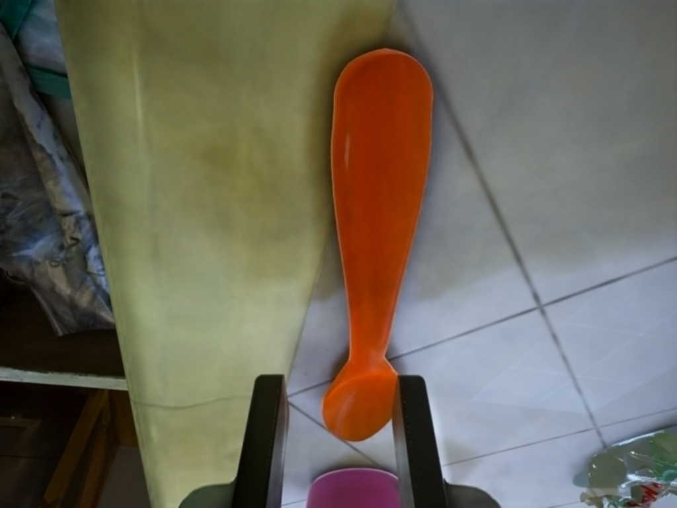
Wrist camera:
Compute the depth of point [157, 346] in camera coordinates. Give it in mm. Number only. 136
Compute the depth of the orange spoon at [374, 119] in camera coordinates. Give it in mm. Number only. 87
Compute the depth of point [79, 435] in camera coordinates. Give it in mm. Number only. 1499
